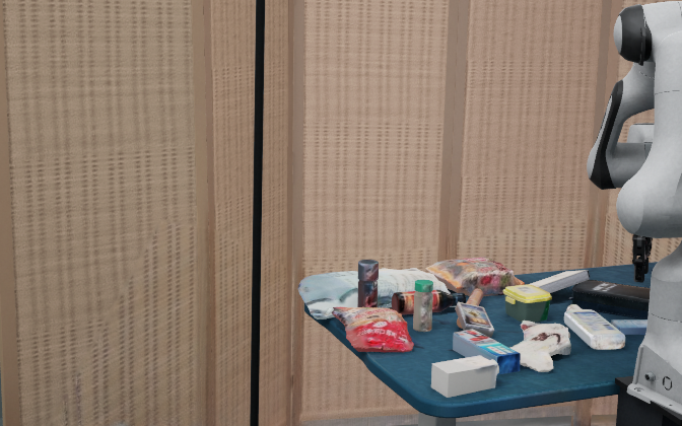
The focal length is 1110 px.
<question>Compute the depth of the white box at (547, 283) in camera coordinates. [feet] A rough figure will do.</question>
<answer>8 feet</answer>
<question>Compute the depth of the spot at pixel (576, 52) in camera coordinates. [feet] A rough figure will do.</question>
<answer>11 feet</answer>
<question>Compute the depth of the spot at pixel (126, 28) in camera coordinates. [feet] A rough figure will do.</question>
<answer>9 feet</answer>
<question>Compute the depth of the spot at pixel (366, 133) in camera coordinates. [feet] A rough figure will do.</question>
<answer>11 feet</answer>
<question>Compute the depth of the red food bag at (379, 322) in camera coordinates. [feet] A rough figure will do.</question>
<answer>7 feet</answer>
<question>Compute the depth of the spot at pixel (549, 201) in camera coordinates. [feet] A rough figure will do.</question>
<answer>11 feet</answer>
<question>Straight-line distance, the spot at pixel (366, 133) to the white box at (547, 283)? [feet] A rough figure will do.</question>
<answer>3 feet</answer>
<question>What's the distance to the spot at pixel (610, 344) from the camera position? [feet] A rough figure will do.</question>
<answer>7 feet</answer>
